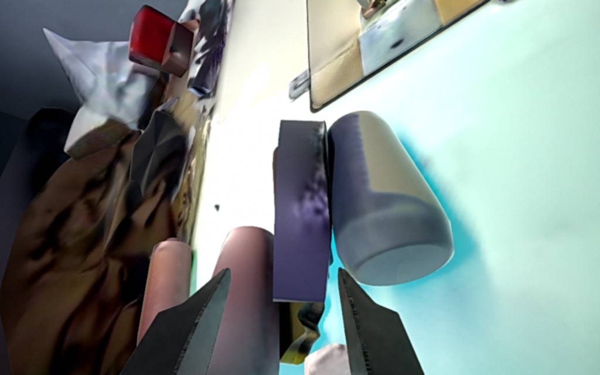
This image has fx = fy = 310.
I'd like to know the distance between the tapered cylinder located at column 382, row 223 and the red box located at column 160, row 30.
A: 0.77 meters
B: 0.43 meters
A
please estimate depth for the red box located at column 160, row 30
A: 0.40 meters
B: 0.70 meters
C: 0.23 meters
B
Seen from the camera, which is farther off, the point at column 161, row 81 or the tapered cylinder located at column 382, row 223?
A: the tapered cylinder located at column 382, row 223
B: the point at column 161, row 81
B
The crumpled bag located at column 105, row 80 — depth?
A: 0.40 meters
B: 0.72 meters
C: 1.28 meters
B
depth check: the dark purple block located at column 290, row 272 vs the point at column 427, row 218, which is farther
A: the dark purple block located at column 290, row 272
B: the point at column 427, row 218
A
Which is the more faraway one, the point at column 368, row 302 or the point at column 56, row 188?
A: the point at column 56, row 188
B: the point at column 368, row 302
A
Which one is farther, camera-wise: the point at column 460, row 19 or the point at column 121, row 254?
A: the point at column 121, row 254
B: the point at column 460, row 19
A
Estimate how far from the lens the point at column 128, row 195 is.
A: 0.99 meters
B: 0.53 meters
B
